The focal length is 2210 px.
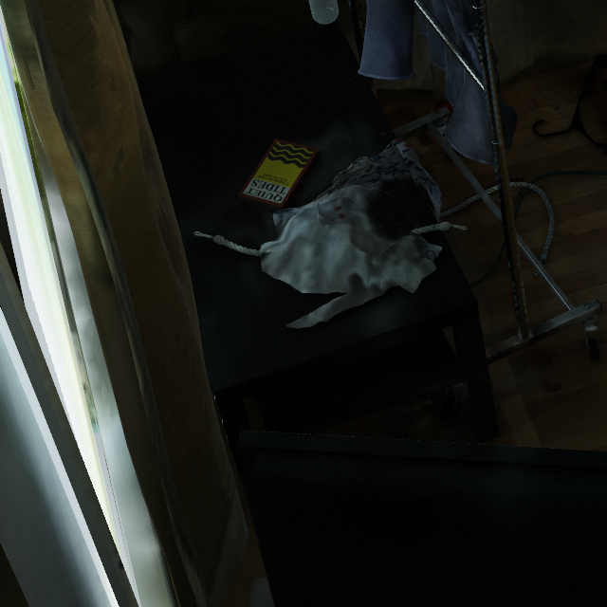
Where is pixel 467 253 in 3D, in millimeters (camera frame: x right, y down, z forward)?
(376, -114, 5075)

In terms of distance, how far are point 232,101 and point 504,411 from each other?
901 mm

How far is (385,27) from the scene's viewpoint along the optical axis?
411.1 centimetres

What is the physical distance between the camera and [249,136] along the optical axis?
478.1cm

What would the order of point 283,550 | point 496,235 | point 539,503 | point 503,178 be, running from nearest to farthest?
point 539,503
point 283,550
point 503,178
point 496,235

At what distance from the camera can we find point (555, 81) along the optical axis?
17.664 ft

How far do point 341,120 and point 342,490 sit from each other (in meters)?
1.70

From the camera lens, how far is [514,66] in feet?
17.60

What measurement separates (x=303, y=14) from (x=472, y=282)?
727 mm

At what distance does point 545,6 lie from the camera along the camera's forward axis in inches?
205.40

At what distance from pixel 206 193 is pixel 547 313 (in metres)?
0.83

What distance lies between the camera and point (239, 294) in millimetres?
4498

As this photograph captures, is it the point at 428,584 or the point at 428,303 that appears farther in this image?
the point at 428,303

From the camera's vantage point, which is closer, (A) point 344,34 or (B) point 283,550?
(B) point 283,550

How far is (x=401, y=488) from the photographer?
3181 millimetres

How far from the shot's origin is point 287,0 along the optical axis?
5053 mm

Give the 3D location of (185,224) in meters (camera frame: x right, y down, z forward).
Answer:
(-0.248, -0.166, 4.644)
